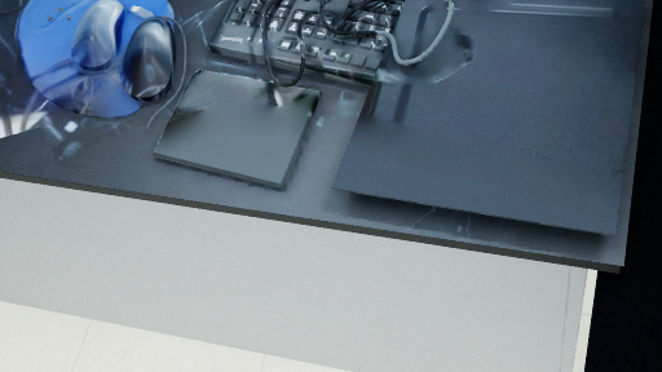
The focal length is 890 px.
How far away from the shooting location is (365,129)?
41.28 inches

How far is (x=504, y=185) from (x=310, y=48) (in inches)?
12.47

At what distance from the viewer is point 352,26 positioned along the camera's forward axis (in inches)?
44.71

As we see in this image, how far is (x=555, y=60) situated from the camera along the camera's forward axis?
3.439 feet

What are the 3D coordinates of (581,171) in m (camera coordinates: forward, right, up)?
(0.970, 0.273, 0.016)

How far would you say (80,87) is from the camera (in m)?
1.202

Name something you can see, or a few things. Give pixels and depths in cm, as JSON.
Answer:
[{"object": "black mouse", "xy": [150, 43], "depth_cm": 117.4}, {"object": "gray mouse", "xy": [100, 26], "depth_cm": 120.8}, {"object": "dark gray slab", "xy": [255, 141], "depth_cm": 109.6}]

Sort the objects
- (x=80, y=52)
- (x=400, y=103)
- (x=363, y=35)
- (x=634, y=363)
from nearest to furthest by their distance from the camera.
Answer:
1. (x=634, y=363)
2. (x=400, y=103)
3. (x=363, y=35)
4. (x=80, y=52)

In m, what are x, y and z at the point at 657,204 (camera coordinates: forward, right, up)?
(1.024, 0.375, -0.022)

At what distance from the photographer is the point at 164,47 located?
46.48 inches

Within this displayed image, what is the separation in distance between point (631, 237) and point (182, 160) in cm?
54.1

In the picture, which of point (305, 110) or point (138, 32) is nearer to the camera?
point (305, 110)

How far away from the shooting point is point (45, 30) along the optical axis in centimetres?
126.2

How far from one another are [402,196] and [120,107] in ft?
1.362

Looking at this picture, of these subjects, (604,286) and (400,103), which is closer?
(604,286)

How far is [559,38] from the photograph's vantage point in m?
1.063

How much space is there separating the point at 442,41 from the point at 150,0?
1.406 feet

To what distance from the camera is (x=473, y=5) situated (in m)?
1.111
